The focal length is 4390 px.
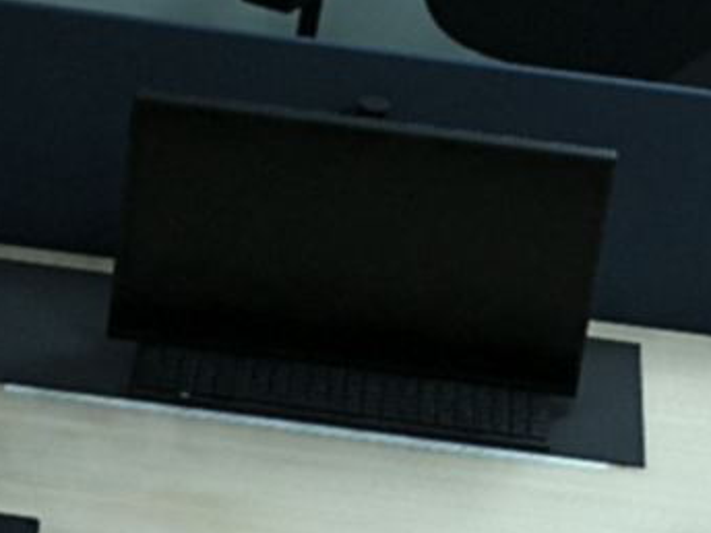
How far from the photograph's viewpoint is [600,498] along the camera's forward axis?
14.485 feet

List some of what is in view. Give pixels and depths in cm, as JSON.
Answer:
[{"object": "monitor", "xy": [205, 205], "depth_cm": 449.3}, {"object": "keyboard", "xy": [348, 401], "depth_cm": 450.8}]

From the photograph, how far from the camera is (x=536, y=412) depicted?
454.4 centimetres

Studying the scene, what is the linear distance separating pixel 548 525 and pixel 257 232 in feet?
1.455

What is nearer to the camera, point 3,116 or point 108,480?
point 108,480

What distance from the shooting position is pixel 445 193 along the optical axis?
4.472 metres

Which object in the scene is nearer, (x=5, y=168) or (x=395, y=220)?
(x=395, y=220)

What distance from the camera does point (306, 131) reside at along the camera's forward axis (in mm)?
4444

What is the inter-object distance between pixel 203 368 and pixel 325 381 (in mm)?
128

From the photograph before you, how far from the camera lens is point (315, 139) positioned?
175.14 inches

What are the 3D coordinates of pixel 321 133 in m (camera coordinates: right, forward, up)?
(-0.035, 4.445, 0.135)

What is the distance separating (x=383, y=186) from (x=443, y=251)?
96 mm

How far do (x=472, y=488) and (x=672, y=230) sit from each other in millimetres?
523

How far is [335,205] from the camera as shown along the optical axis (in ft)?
14.716

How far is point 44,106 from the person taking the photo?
475.8 centimetres

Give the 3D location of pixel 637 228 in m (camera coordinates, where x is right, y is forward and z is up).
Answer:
(0.308, 4.790, 0.042)

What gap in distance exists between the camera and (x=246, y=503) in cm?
430.5
